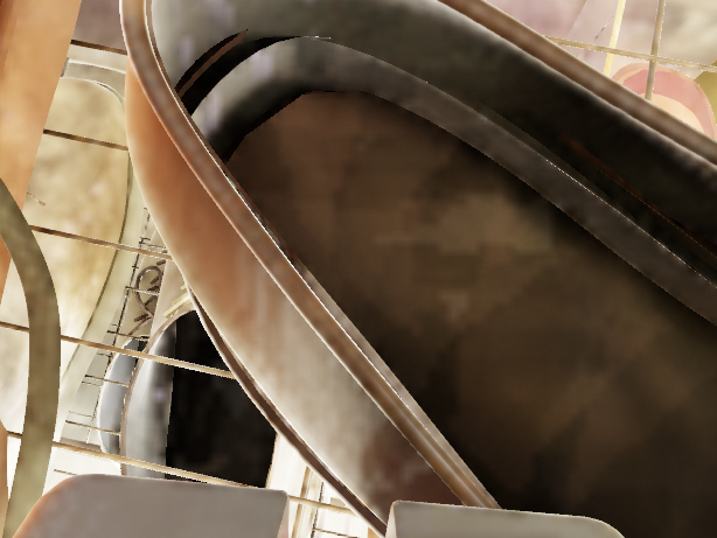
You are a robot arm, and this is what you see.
> From the camera's point of view, is the shoe rack at (99, 347) more than 11 in away?
A. No B. Yes
A
> Estimate the distance from the camera to the spot at (8, 84).
A. 5.6 in B. 10.6 in C. 19.9 in D. 3.0 in
A
> Has the spot at (468, 461) got more than 3.2 in of space between it and the camera?
A. Yes B. No
A
